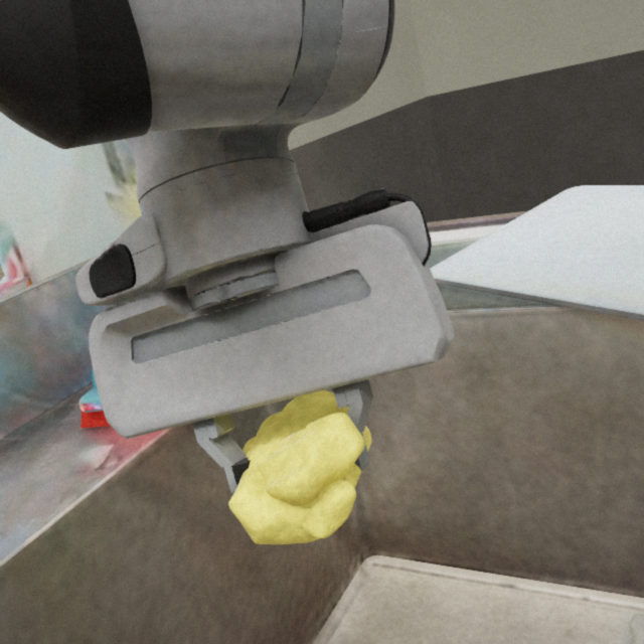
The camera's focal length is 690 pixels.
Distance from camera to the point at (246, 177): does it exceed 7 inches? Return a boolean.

true

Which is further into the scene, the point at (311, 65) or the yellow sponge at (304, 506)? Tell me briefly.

The yellow sponge at (304, 506).

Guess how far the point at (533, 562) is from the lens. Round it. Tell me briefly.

Somewhere near 26 inches.

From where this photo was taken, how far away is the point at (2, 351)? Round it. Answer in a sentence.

I'd say 23 inches.

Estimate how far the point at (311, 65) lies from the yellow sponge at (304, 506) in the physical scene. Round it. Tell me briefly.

approx 8 inches

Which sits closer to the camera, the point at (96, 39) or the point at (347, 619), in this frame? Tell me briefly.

the point at (96, 39)

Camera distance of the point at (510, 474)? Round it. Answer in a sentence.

The camera is 25 inches from the point at (510, 474).

